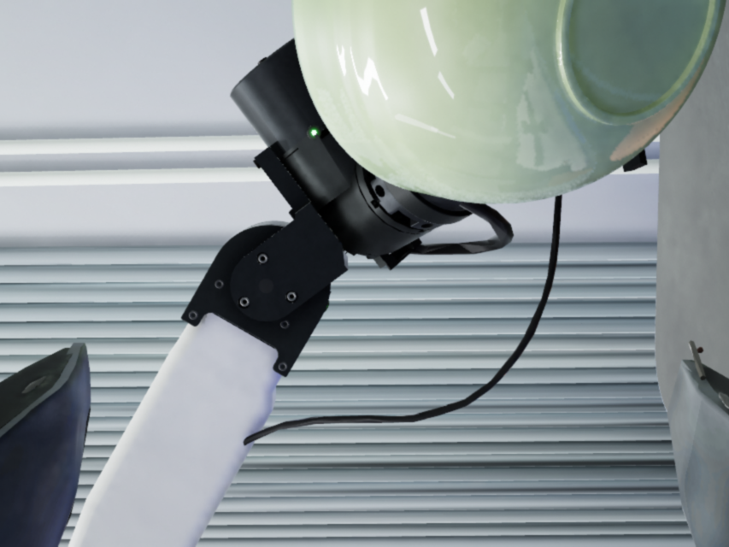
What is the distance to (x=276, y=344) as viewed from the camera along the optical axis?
0.495 metres

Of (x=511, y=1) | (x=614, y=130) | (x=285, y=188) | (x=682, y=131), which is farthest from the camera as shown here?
(x=682, y=131)

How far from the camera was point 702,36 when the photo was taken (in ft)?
0.981

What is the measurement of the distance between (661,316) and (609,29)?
59.5cm

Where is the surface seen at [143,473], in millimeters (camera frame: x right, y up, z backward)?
(-112, -101, -500)

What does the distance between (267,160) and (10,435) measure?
0.389 meters

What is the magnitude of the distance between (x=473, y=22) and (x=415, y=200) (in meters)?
0.186

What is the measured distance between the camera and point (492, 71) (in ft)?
0.890

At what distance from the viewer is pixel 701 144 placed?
73.3 cm

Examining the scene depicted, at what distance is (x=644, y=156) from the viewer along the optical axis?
1.553 feet

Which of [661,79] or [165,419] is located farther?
[165,419]

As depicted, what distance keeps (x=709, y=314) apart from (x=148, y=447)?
42.6 centimetres

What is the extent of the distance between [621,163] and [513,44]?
0.071m

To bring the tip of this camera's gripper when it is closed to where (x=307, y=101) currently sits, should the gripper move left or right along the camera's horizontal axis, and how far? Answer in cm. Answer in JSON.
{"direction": "left", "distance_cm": 2.9}

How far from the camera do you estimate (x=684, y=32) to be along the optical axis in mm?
294

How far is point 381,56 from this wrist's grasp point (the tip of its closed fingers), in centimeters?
16.5

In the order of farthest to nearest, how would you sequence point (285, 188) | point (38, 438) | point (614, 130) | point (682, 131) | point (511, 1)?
1. point (682, 131)
2. point (285, 188)
3. point (614, 130)
4. point (511, 1)
5. point (38, 438)

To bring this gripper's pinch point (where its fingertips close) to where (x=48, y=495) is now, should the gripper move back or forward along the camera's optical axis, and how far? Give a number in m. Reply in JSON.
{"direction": "back", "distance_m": 0.020}

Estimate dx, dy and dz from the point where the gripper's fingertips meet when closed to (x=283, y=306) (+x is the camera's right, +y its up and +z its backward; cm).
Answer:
(-4.1, -0.1, -35.0)

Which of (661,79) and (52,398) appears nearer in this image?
(52,398)

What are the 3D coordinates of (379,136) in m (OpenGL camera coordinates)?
(0.004, 0.042, -0.303)

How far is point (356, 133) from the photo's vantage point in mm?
311

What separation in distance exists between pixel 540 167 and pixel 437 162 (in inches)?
1.21

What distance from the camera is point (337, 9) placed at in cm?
28.5

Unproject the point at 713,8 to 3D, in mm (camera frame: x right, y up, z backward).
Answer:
(103, 78, -296)

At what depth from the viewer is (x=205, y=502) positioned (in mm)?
503

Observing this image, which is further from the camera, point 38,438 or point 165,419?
point 165,419
